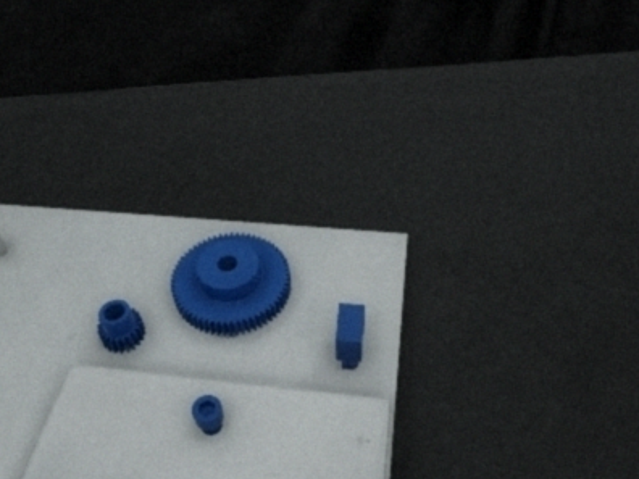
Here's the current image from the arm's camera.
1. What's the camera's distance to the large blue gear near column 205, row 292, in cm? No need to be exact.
36 centimeters
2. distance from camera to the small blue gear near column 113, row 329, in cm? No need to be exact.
34 centimeters
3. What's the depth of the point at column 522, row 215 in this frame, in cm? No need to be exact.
41 centimeters
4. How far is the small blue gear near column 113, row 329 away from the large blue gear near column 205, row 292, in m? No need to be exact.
0.05 meters
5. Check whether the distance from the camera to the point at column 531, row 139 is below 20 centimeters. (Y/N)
N
